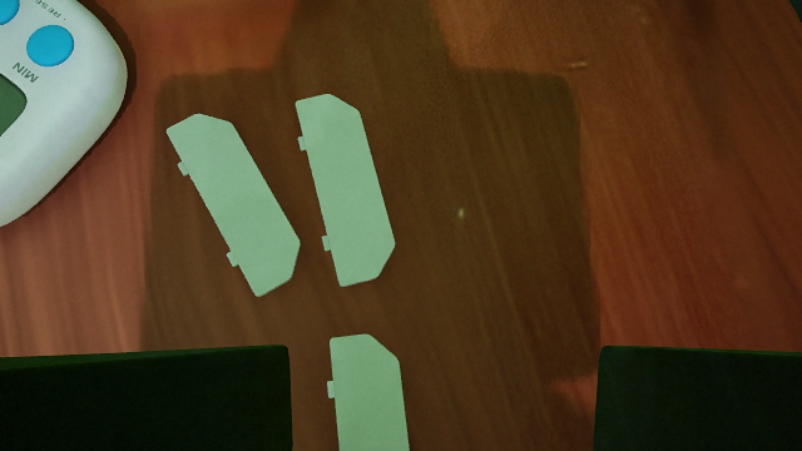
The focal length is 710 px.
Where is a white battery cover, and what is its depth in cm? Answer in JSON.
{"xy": [362, 258], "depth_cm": 17.6}
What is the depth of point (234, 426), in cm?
5.4
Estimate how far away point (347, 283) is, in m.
0.174
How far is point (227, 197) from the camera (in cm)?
18.1
